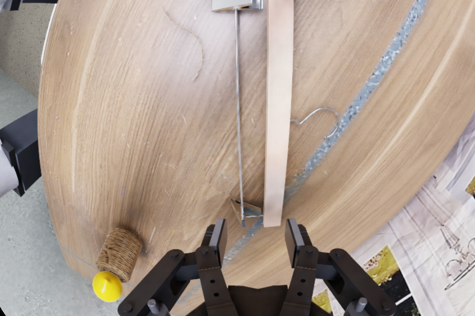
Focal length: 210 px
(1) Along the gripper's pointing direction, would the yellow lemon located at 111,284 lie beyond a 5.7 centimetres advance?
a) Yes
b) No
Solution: b
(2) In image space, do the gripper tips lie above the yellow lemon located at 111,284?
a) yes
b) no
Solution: a
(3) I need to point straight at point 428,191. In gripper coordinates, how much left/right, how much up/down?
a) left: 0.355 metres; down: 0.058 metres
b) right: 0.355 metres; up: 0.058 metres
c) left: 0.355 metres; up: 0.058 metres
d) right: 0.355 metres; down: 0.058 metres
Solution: d
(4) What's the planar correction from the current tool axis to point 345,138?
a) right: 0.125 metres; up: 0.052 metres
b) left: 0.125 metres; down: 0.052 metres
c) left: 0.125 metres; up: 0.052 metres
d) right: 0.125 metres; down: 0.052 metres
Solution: a
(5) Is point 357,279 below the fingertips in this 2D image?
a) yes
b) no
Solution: a
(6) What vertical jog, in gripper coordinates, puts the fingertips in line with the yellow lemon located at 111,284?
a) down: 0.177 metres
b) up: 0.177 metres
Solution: a
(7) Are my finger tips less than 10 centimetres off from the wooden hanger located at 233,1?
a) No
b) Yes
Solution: a
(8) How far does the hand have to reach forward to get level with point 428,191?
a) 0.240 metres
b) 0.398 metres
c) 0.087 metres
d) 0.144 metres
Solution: d
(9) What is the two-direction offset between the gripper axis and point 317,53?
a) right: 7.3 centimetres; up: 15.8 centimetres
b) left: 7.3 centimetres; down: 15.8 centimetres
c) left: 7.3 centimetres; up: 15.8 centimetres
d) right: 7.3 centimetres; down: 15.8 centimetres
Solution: a
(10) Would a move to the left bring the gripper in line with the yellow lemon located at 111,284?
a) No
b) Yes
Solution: b
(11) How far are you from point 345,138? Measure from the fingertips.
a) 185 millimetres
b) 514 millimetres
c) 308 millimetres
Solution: a
